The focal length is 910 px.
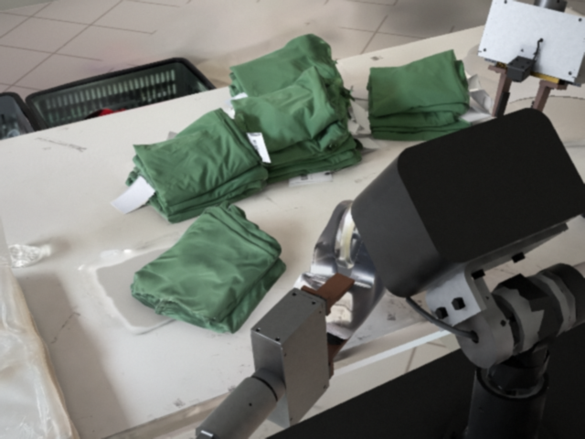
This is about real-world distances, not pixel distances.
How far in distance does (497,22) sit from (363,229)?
0.790m

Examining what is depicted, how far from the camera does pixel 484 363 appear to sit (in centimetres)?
50.0

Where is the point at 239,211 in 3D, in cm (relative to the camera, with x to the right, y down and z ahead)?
(-7.8, -1.2, 135.6)

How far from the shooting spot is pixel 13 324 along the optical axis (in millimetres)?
1203

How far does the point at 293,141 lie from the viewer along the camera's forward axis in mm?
1519

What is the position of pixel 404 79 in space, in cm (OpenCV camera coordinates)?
(20.7, -26.0, 168.2)

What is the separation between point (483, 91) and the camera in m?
1.655

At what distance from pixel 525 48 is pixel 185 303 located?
22.61 inches

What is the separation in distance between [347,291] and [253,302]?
227mm

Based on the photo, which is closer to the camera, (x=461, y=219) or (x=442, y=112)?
(x=461, y=219)

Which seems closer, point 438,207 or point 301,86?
point 438,207

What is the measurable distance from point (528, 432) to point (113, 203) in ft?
3.466

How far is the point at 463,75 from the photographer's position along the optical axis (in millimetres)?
1665

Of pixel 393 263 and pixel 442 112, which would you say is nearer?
pixel 393 263

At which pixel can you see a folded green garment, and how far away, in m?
(206, 163), 1.480 m

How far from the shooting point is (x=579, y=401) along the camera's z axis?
619 millimetres

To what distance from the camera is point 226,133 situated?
4.936ft

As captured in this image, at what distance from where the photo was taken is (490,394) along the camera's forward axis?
0.532 meters
